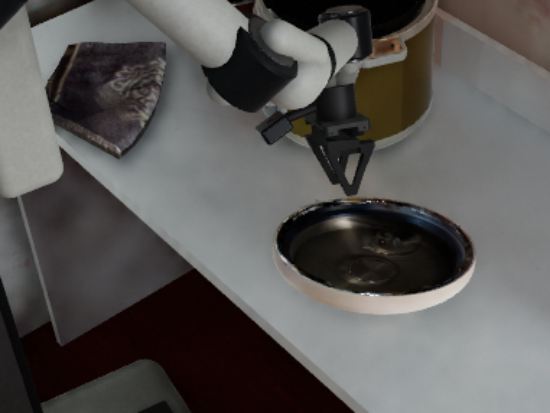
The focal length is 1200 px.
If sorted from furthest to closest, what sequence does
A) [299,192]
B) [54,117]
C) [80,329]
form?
[80,329], [54,117], [299,192]

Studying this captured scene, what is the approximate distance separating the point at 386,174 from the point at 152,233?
897mm

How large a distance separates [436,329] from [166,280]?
121.4 cm

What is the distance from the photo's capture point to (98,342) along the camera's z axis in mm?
2581

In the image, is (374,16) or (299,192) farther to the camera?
(374,16)

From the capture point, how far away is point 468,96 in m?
1.927

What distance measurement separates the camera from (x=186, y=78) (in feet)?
6.569

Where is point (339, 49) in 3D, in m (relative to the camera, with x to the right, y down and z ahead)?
(0.074, -0.179, 1.396)

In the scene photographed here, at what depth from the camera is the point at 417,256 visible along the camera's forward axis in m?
1.609

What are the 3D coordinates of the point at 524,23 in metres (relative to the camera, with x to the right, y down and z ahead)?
(0.376, -0.274, 1.840)

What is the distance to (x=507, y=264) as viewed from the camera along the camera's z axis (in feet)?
5.406

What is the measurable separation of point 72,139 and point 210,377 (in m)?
0.774

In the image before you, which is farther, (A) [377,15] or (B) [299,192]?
(A) [377,15]

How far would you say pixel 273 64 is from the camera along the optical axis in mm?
1231

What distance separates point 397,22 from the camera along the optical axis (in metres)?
1.703

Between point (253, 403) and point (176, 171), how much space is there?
0.766 metres

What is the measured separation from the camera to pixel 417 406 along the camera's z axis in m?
1.477
